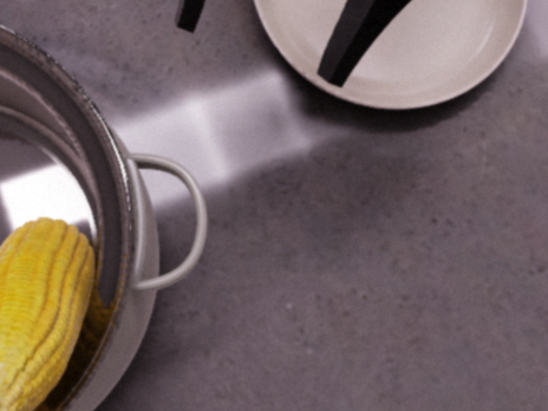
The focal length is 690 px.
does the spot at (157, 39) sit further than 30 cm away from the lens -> yes
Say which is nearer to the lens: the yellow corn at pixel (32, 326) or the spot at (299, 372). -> the yellow corn at pixel (32, 326)
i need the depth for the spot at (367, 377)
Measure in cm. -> 46.4 cm
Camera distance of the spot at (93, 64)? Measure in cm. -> 48.5 cm
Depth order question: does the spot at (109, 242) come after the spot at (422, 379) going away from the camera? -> no
